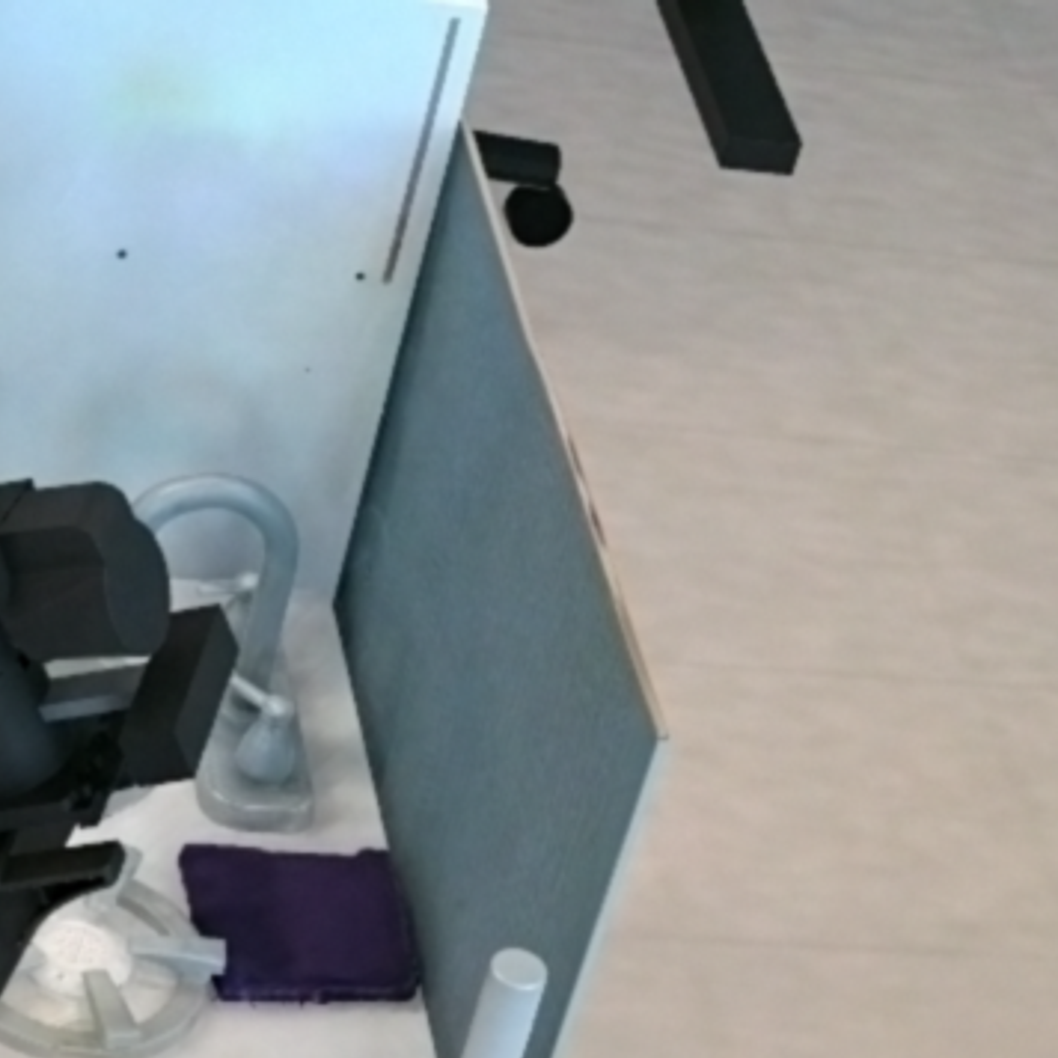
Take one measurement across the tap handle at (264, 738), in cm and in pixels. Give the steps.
Real span ≈ 5.2 cm
Edge pixels: (261, 689), (268, 787)
Span in the image = √((268 − 261)² + (787 − 689)²) = 98 px
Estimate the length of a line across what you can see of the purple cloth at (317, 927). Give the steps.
Real span ≈ 10.7 cm
Edge pixels: (196, 927), (409, 927)
Span in the image = 409 − 196 = 213 px
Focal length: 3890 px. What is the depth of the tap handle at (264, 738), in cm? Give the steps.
Distance = focal length × real span ÷ span in the image = 3890 × 5.2 ÷ 98 = 206.4 cm
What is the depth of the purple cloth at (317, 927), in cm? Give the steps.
Distance = focal length × real span ÷ span in the image = 3890 × 10.7 ÷ 213 = 195.4 cm
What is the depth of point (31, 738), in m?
1.636
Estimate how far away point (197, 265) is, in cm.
199.7
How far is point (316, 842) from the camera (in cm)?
198.9
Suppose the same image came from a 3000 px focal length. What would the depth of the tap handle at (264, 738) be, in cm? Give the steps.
Distance = focal length × real span ÷ span in the image = 3000 × 5.2 ÷ 98 = 159.2 cm
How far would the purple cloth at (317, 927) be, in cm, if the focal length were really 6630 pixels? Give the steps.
Distance = focal length × real span ÷ span in the image = 6630 × 10.7 ÷ 213 = 333.1 cm
